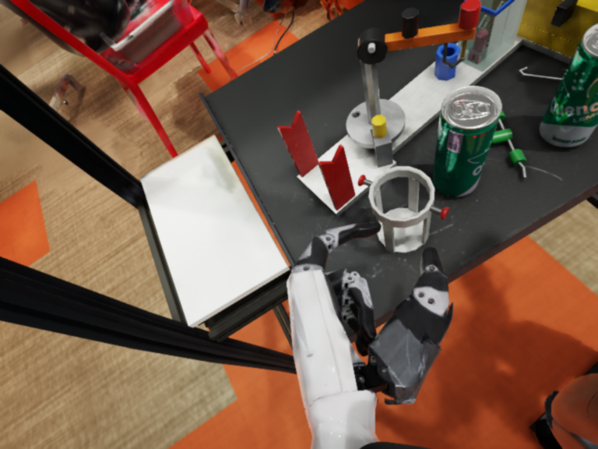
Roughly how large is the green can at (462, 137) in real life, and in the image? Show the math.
Real size ≈ 12.9 cm
Opposite edges: (445, 195), (478, 86)
Size in pixels = √((478 − 445)² + (195 − 86)²) = 114 px
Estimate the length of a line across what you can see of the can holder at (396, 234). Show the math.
Real size ≈ 5.9 cm
Opposite edges: (376, 217), (434, 195)
Size in pixels = √((434 − 376)² + (217 − 195)²) = 62 px
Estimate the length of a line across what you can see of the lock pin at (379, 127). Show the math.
Real size ≈ 2.7 cm
Opposite edges: (378, 115), (380, 137)
Size in pixels = √((380 − 378)² + (137 − 115)²) = 22 px
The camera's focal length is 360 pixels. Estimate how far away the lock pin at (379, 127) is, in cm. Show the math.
Distance = focal length × real size / size in pixels = 360 × 2.7 / 22 = 44.2 cm
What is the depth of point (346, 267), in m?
0.43
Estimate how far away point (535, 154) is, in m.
0.43
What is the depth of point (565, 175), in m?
0.41
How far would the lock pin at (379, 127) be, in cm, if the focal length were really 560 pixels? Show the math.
Distance = focal length × real size / size in pixels = 560 × 2.7 / 22 = 68.7 cm
